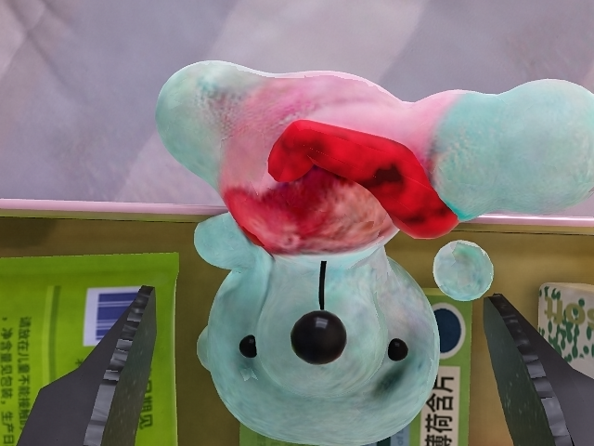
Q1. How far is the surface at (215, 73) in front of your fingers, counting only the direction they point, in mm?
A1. 6mm or so.

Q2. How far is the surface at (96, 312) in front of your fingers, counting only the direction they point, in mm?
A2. 9mm or so.

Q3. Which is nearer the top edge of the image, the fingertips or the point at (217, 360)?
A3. The fingertips are closer to the top edge than the point at (217, 360).

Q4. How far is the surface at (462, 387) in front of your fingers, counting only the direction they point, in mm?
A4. 12mm or so.

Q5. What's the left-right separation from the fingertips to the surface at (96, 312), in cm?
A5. Looks like 5.8cm to the left.

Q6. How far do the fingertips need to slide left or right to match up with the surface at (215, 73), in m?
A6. Roughly 0.021m to the left for the surface at (215, 73).

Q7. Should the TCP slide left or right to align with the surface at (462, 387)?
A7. Pretty sure it's right.

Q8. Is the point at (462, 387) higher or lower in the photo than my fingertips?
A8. The point at (462, 387) is lower in the photo.

